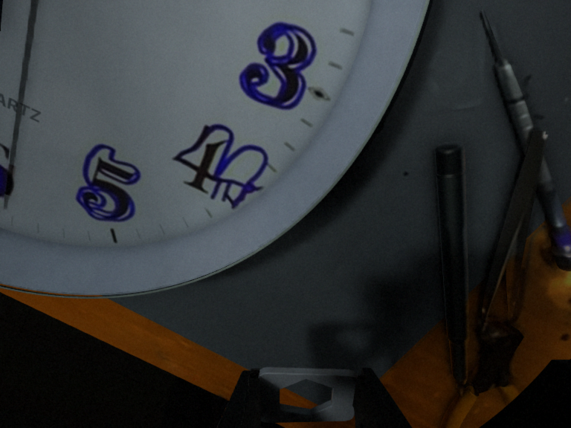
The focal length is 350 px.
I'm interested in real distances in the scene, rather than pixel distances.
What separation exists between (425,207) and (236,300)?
102 mm

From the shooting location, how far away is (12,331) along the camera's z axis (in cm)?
133.7

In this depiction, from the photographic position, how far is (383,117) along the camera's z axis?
119 mm

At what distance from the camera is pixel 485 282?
173mm

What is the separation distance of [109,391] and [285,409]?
5.454 ft

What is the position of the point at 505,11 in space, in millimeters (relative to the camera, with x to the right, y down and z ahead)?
(79, -73, 126)

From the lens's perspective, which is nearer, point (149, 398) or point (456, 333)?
point (456, 333)

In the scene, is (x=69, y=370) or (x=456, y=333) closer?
(x=456, y=333)

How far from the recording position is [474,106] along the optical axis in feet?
0.457

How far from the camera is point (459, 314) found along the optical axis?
0.547 ft

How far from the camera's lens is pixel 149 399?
145.7 cm

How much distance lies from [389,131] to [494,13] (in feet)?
0.176

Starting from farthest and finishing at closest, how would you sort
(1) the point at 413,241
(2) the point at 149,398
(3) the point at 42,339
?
(2) the point at 149,398, (3) the point at 42,339, (1) the point at 413,241

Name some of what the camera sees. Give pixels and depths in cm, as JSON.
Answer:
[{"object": "silver precision screwdriver", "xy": [521, 109], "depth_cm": 13.3}, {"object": "slim black cylinder", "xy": [454, 195], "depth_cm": 14.2}, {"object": "yellow handled cutters", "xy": [502, 348], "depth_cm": 17.8}]

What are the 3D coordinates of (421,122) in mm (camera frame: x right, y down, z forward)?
(55, -37, 142)

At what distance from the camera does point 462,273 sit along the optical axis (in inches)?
6.19

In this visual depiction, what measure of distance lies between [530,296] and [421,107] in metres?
0.113

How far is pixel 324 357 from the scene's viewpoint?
0.631ft
